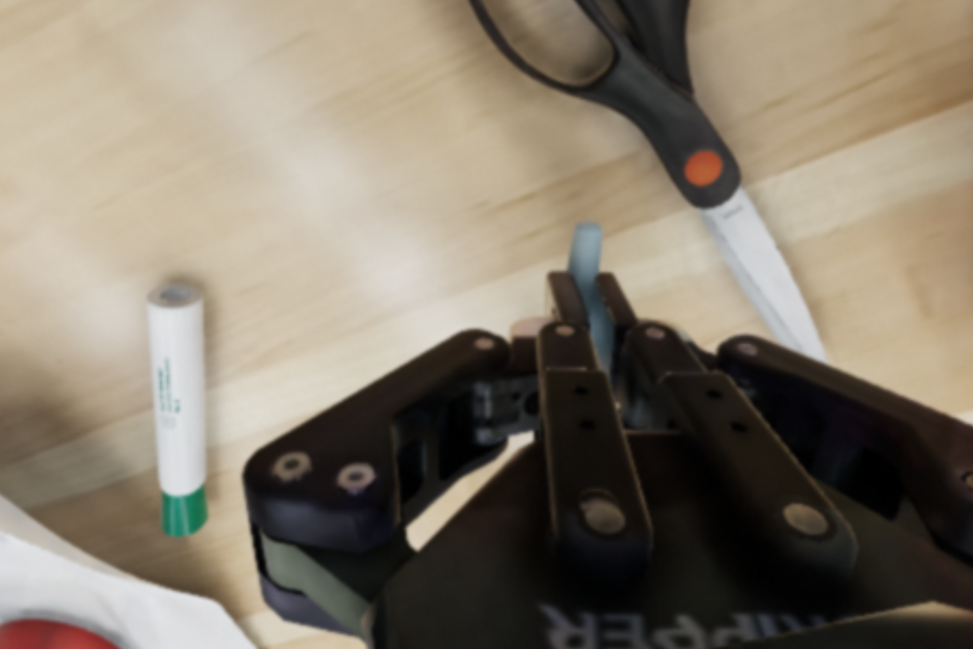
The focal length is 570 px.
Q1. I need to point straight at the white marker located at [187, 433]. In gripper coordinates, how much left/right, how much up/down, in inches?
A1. left: 5.6 inches, down: 2.7 inches

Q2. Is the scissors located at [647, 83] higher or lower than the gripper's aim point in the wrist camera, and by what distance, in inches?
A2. up: 2.4 inches

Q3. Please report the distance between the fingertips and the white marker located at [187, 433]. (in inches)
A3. 6.3 inches

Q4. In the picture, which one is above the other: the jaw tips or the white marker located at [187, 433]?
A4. the jaw tips

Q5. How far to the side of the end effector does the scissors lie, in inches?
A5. right: 0.7 inches

